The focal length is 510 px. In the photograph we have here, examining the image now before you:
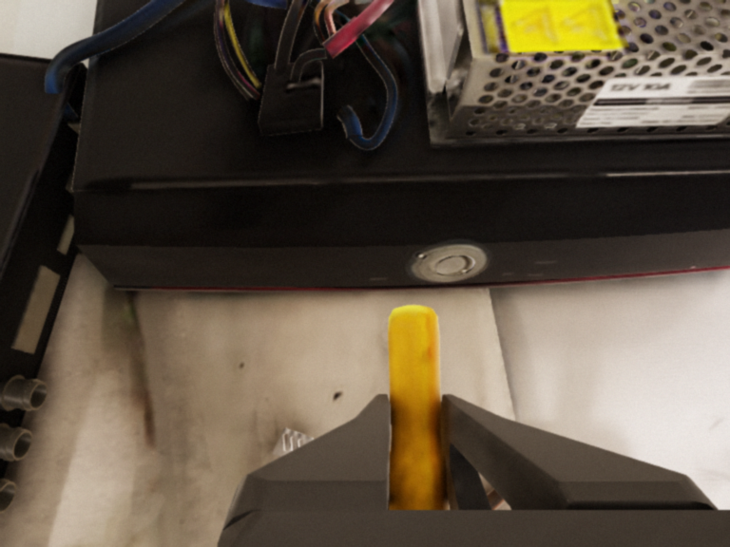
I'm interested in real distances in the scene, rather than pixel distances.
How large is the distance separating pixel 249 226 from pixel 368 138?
0.051 metres

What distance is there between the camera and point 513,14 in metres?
0.143

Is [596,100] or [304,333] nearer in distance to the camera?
[596,100]

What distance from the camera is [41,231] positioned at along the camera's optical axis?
18.0 centimetres

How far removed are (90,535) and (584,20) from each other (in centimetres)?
22.4

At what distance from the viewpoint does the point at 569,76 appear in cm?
14.6

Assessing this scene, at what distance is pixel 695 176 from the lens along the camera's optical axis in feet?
0.584

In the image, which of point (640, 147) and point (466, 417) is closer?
point (466, 417)

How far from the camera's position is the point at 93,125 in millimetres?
178

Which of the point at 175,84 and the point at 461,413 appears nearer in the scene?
the point at 461,413

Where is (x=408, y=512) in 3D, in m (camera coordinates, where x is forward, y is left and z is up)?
(0.059, -0.005, -0.028)

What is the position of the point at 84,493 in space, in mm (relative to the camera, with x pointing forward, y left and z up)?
(177, 97, -76)

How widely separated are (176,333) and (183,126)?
76 millimetres

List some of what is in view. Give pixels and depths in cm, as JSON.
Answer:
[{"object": "coloured wires", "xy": [295, 82], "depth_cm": 17.5}]

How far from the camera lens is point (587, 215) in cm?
17.5

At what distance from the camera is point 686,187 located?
177 millimetres

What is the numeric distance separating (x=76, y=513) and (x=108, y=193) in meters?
0.110

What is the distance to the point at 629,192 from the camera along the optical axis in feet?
0.578
